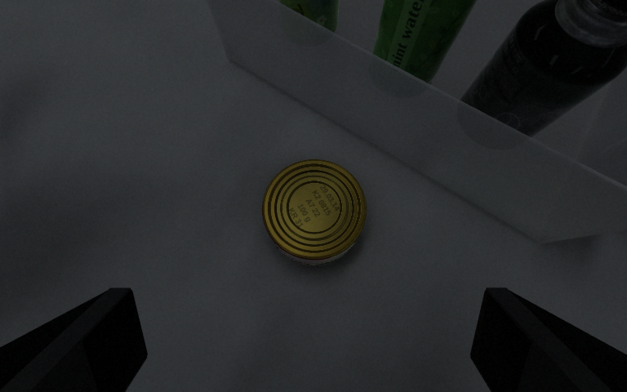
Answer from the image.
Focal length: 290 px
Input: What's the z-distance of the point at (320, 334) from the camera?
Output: 205 mm
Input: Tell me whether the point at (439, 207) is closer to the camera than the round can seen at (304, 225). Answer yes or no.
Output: no
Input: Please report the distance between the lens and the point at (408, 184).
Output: 242 mm
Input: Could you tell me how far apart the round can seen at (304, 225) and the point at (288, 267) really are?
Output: 43 mm
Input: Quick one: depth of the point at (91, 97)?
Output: 271 mm
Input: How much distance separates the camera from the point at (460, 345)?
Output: 202 mm
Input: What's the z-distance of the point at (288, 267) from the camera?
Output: 220 mm
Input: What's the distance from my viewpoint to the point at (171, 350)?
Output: 202 mm
